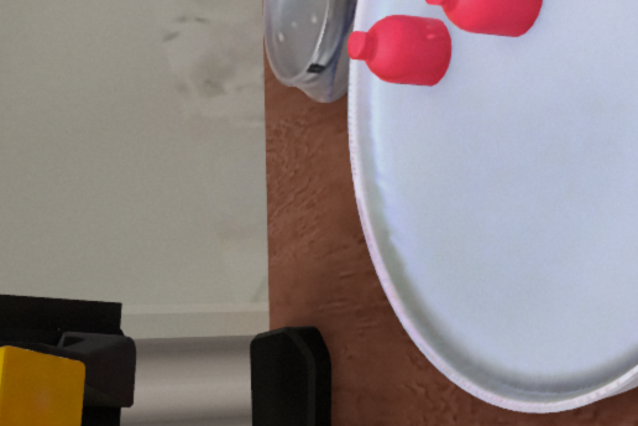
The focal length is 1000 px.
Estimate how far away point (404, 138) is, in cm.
43.4
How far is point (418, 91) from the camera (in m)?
0.426
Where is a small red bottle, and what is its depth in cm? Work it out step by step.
Pixel: (407, 51)
Edges: (347, 45), (451, 53)
Apparent size = √((451 − 347)² + (53 − 45)²) = 104 px
Actual size ≈ 4.1 cm
Distance = focal length × actual size / apparent size = 1000 × 4.1 / 104 = 39.4 cm
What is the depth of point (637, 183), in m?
0.303
